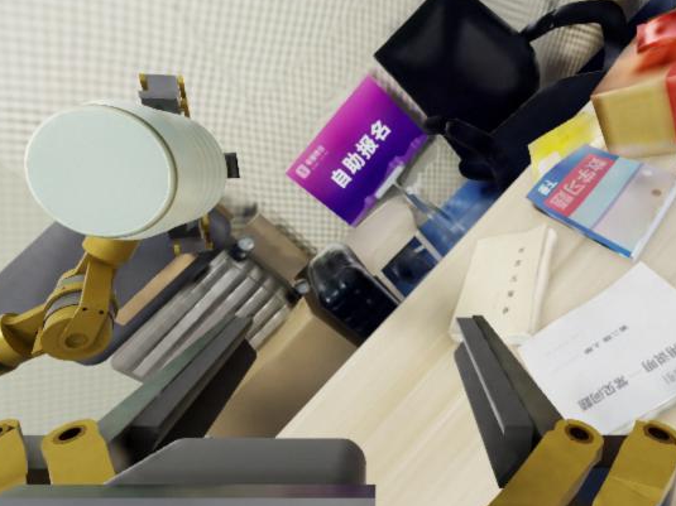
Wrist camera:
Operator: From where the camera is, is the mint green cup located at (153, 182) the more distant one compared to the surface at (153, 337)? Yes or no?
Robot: no
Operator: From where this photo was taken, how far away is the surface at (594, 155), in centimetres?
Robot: The camera is separated from the surface at (594, 155) by 53.9 centimetres.
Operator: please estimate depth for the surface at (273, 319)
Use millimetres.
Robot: The camera sees the surface at (273, 319) at a depth of 1422 millimetres.
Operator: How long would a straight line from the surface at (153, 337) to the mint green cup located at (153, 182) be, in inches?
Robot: As the crow flies, the surface at (153, 337) to the mint green cup located at (153, 182) is 50.0 inches.
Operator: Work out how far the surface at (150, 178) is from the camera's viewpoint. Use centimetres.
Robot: In this image, the depth of the surface at (150, 178) is roughly 19.0 centimetres.
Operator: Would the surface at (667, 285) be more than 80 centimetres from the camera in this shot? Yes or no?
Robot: no
